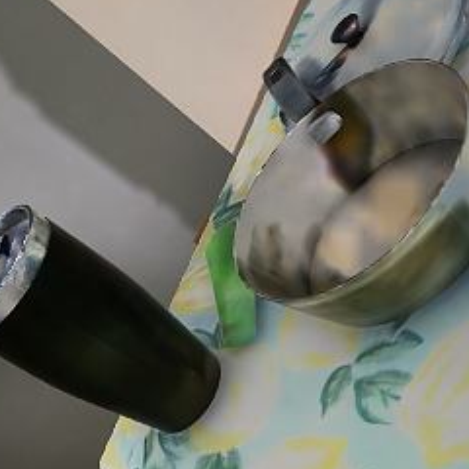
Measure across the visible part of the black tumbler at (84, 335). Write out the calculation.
Physical size: about 8.4 cm
Endpoints: (52, 386), (124, 273)
Size in the image = sqrt((124 - 52)^2 + (386 - 273)^2) = 134 px
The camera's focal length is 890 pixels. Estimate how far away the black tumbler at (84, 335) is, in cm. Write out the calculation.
Depth = focal length * physical size / size in the image = 890 * 8.4 / 134 = 55.8 cm
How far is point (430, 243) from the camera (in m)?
0.446
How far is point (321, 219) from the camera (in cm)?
58.8
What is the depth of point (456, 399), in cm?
43.6
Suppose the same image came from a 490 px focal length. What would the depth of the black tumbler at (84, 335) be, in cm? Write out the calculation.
Depth = focal length * physical size / size in the image = 490 * 8.4 / 134 = 30.7 cm
